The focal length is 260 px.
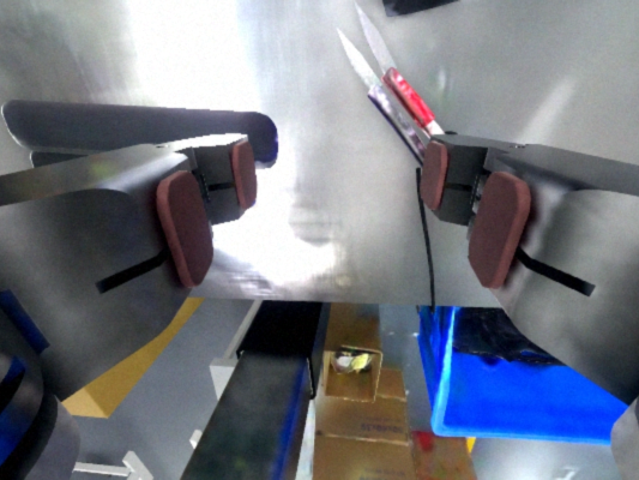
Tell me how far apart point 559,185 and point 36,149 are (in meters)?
0.340

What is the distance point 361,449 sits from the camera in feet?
4.365

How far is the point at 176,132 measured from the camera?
20.4 cm

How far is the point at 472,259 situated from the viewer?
7.7 cm

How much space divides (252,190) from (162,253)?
0.252 ft

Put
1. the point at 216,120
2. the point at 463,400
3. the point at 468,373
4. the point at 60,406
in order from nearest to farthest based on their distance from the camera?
the point at 60,406 → the point at 216,120 → the point at 463,400 → the point at 468,373

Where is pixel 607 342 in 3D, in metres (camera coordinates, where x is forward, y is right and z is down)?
(0.044, 0.053, 0.019)

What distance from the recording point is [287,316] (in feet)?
1.790

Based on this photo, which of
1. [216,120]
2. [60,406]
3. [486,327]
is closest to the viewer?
[60,406]

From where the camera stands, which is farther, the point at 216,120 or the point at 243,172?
the point at 216,120

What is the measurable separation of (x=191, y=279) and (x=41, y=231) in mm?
30

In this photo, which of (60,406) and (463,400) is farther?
(463,400)

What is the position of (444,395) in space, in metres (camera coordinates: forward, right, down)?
(0.393, 0.198, 0.244)

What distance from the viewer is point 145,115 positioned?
203 millimetres

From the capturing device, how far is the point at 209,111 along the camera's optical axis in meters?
0.194

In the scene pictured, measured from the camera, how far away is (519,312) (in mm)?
57

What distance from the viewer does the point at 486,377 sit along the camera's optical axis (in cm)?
51.3

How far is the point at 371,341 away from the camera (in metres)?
1.145

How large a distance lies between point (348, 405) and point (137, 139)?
5.480 ft

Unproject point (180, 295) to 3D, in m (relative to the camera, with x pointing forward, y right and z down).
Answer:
(0.068, -0.035, 0.014)

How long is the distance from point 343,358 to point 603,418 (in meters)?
0.953

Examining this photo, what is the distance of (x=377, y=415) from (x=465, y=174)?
167.6cm

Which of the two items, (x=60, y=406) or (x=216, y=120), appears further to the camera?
(x=216, y=120)
